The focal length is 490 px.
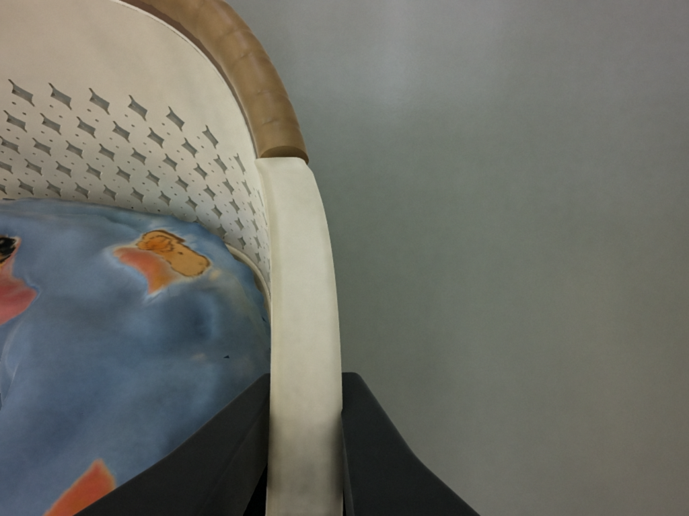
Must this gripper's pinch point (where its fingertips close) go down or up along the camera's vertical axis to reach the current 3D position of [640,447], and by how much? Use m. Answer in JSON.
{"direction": "down", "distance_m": 0.079}

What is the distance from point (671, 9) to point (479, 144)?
190 millimetres

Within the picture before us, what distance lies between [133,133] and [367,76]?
0.210 metres

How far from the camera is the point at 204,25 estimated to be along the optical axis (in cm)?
9.9

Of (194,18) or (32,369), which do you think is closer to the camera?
(194,18)

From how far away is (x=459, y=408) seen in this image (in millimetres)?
274

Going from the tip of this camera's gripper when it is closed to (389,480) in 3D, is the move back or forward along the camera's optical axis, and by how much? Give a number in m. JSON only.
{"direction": "back", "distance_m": 0.041}

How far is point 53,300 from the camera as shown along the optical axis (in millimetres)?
151

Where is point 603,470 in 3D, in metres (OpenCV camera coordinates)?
(0.141, 0.116, 0.265)

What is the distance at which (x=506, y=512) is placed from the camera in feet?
0.848

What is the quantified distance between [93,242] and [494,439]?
8.81 inches

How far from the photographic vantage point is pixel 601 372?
0.281 m

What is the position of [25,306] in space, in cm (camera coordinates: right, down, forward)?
(-10.2, 1.6, 15.5)

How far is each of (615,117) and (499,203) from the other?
0.107 metres

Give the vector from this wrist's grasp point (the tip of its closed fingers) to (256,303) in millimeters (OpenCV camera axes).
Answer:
(-31, -7, 115)

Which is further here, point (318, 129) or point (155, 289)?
point (318, 129)

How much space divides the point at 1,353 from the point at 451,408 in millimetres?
214

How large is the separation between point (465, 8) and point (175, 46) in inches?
12.08

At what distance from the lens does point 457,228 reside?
307 mm

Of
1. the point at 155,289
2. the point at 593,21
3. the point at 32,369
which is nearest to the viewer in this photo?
the point at 32,369

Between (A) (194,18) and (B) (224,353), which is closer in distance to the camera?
(A) (194,18)

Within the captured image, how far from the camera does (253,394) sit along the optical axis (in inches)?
2.84

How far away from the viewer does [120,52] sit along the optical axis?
0.129 metres

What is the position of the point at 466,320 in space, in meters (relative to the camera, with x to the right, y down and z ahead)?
(0.073, 0.037, 0.289)

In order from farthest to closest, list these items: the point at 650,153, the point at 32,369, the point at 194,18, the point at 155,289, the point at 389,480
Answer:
the point at 650,153
the point at 155,289
the point at 32,369
the point at 194,18
the point at 389,480

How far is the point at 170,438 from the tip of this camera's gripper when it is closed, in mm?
47

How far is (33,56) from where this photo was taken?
138 millimetres
